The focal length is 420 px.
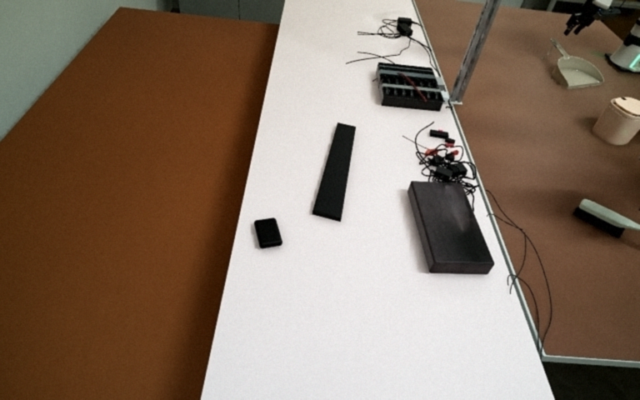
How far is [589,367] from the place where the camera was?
168.4cm

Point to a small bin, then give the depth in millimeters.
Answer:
(622, 124), 1527 millimeters

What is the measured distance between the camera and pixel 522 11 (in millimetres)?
2524

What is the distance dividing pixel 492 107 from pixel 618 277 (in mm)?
817

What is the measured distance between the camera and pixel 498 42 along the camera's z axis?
215.8 centimetres

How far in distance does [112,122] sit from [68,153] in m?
0.21

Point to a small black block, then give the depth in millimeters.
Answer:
(272, 233), 1085 millimeters

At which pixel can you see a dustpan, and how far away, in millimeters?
[579, 72], 1995 millimeters

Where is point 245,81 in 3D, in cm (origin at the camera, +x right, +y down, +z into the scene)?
(-32.9, -52.4, 185.3)

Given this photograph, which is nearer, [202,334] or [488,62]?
[202,334]

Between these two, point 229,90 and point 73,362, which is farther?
point 229,90

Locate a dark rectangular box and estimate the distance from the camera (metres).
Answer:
(442, 223), 1.135 metres

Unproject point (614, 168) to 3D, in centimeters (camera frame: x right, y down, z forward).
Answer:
(103.9, -11.0, 148.2)

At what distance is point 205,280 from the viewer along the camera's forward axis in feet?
3.69

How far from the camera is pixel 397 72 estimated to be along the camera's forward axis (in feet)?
5.57

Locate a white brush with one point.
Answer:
(587, 207)

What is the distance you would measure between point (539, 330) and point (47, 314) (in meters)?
1.17

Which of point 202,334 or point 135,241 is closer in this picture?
point 202,334

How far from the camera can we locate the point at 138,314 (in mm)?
1036

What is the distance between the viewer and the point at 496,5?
1.41 metres

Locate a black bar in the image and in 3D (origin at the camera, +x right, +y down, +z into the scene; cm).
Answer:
(337, 163), at (5.3, -11.3, 131.3)

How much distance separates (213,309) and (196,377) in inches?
6.80

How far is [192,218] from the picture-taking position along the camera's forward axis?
1.27 m
